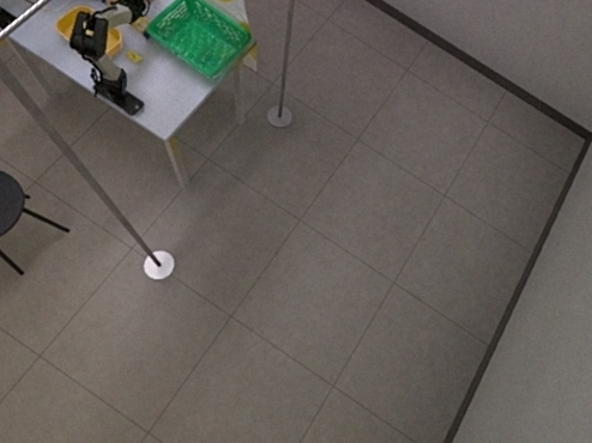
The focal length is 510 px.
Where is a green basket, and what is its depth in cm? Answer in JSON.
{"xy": [176, 30], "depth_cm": 218.2}
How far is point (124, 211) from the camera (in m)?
2.604
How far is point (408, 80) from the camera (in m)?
3.199
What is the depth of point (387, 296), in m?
2.688
